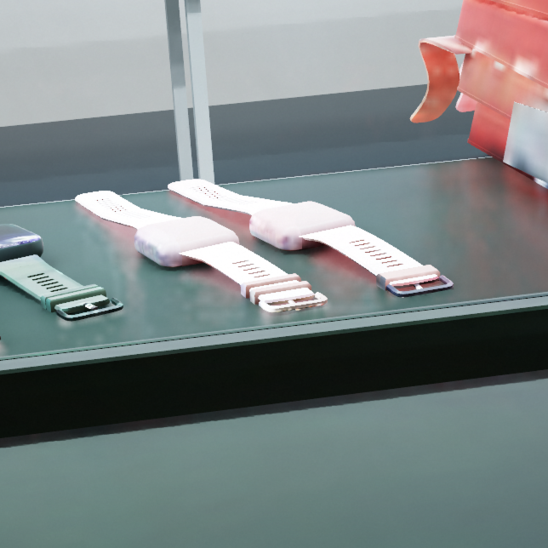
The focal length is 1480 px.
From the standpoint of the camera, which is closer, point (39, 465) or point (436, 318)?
point (39, 465)

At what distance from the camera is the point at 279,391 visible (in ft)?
1.557

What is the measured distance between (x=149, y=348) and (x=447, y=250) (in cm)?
20.7

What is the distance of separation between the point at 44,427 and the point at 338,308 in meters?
0.148

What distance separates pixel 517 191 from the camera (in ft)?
2.411

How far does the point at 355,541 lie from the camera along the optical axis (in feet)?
1.239

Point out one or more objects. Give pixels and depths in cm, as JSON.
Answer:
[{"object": "green watch", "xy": [16, 255], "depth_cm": 65.0}, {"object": "pink watch", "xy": [163, 231], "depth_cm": 65.3}]

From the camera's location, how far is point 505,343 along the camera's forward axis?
0.485 m

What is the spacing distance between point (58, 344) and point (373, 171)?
296mm

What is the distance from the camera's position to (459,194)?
0.736 m

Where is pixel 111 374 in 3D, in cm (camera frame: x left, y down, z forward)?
(5.1, 3.2, 46.3)

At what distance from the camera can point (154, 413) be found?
469 millimetres

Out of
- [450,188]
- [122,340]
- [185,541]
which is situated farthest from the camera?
[450,188]

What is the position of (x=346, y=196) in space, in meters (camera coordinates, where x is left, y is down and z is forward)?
(-0.037, -0.039, 0.747)

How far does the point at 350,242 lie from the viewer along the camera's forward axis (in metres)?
0.629

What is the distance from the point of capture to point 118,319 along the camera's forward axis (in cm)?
57.4

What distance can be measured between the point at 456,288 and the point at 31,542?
0.247 m
